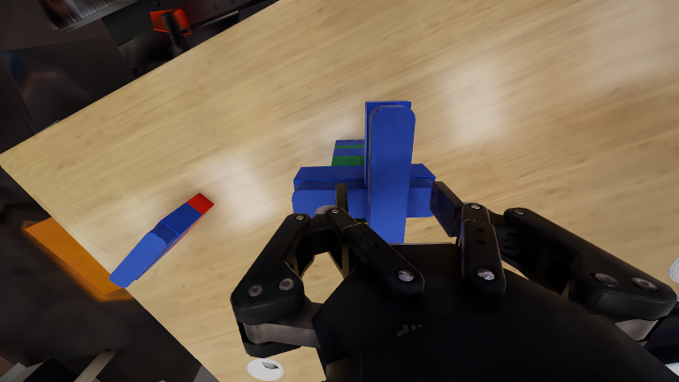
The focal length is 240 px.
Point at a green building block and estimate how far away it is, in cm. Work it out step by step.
Position in the image: (343, 160)
Edge pixels: (331, 161), (359, 160)
Span in pixels = sqrt((359 - 331)^2 + (161 - 160)^2) = 28 px
Physical span: about 3.1 cm
Distance from the camera = focal length * physical span / span in pixels = 240 * 3.1 / 28 = 26.6 cm
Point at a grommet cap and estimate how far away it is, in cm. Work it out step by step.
Position in the image: (255, 367)
Edge pixels: (248, 370), (282, 370)
Span in pixels = 282 - 248 = 34 px
Physical span: about 8.8 cm
Distance from the camera = focal length * physical span / span in pixels = 240 * 8.8 / 34 = 62.1 cm
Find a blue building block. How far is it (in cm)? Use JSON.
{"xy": [395, 145], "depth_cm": 15.9}
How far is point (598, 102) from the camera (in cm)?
33.7
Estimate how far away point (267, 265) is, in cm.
8.9
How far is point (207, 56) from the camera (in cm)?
32.6
